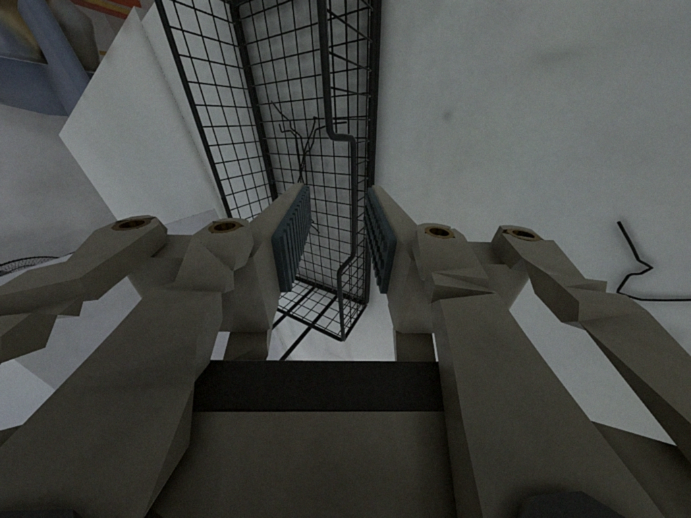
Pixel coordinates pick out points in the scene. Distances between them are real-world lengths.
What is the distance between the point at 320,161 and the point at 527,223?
15.7 cm

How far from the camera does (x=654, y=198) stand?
0.330 feet

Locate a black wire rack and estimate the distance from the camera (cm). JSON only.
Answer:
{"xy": [374, 66], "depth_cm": 12.8}

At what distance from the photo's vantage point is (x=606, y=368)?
0.146 meters

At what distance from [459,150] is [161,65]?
1.041 ft

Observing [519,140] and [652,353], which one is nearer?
[652,353]

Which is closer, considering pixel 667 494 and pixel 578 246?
pixel 667 494

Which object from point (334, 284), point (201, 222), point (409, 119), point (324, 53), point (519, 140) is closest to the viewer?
point (324, 53)

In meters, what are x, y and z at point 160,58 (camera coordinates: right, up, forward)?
(-0.194, 0.212, 0.221)

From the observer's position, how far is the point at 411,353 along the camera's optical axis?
51 millimetres

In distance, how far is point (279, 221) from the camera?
2.38 inches

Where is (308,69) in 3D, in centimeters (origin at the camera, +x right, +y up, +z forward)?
(-2.7, 13.8, 15.2)

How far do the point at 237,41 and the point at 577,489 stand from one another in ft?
0.826

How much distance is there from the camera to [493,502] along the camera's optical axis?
12 mm

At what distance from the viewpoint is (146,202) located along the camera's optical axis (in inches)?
17.03

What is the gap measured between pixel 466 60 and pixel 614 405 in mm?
256

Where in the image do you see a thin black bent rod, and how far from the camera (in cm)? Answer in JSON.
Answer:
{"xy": [624, 233], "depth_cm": 10.9}

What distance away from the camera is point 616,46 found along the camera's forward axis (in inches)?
3.42

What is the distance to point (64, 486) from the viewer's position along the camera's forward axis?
1.3 centimetres
